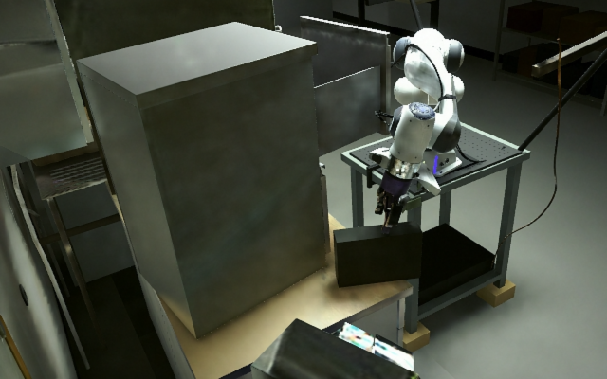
> In this picture, how far from the camera is the spot at pixel (x=307, y=111)? I need it in feet. Number only.
4.4
> In terms of distance from the camera, by what margin does the spot at pixel (x=128, y=357) exceed the spot at pixel (x=409, y=74)? I need it in feet. Number only.
3.3
> the spot at pixel (x=152, y=351) further than 5 feet from cam
Write 1 for yes and 0 for no.
1
> Can you estimate how far the spot at pixel (x=445, y=222) is from the spot at pixel (x=192, y=200)? I need it in feet. Number only.
6.4
